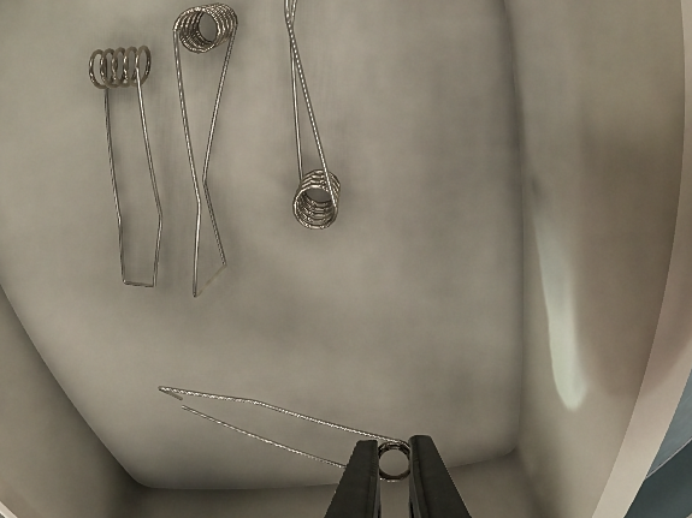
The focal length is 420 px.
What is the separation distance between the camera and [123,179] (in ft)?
0.328

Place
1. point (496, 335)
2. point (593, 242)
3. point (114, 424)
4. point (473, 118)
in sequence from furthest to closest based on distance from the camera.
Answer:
point (114, 424) > point (496, 335) > point (473, 118) > point (593, 242)

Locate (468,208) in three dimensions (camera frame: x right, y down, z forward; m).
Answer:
(0.030, -0.013, 0.102)

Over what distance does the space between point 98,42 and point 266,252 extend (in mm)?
71

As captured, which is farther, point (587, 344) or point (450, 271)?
point (450, 271)

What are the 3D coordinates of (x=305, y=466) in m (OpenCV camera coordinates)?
(-0.017, 0.081, 0.151)

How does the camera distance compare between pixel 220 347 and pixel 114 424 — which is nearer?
pixel 220 347

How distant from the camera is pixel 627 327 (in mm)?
61

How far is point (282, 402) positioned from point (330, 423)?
4.5 cm

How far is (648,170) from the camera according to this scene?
0.159 ft

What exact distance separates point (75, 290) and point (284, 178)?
0.079 m

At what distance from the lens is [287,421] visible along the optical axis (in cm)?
13.8

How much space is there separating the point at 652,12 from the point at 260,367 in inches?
5.06

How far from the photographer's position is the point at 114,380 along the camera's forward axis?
0.437 ft

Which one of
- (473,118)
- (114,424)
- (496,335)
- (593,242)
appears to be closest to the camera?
(593,242)

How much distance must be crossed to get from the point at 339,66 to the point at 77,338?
0.121 metres

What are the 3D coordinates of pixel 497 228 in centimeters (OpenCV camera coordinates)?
(3.9, -0.8, 10.4)

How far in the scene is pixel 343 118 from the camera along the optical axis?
0.304ft

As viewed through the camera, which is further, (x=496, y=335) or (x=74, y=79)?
(x=496, y=335)

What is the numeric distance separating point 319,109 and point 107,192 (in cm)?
6.1

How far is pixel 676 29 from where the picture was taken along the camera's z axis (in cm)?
3.4

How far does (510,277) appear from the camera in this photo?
11.0cm

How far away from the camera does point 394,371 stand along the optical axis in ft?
0.415
